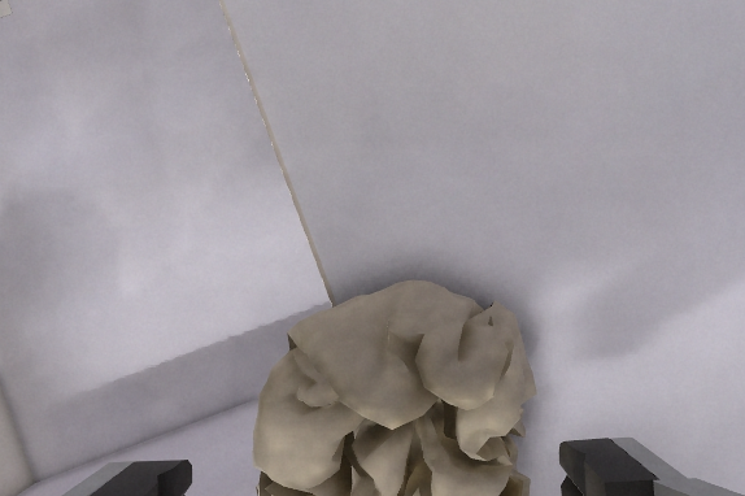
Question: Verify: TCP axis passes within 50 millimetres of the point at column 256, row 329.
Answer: No.

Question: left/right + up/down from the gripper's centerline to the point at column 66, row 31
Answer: 247 millimetres left, 221 millimetres up.

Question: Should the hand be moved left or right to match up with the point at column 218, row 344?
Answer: Left.

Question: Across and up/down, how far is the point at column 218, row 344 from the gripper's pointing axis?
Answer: 130 millimetres left, 16 millimetres down.

